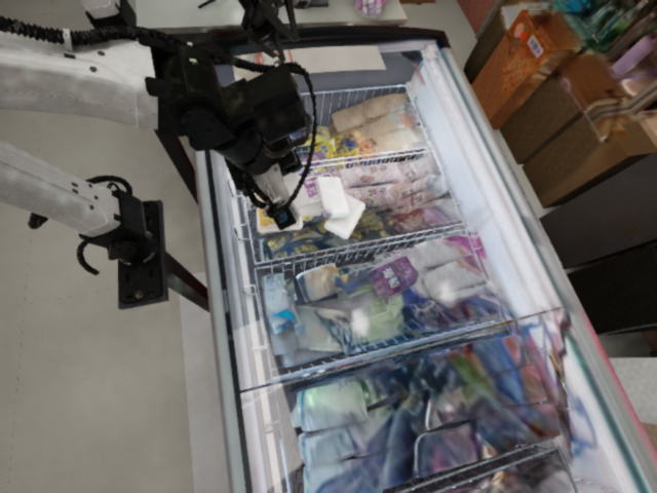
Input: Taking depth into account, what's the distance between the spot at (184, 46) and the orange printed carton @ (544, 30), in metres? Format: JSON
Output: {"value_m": 2.07}
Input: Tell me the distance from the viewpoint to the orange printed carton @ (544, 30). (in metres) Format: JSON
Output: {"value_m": 1.61}
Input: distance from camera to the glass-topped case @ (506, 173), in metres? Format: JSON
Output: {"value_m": 0.81}
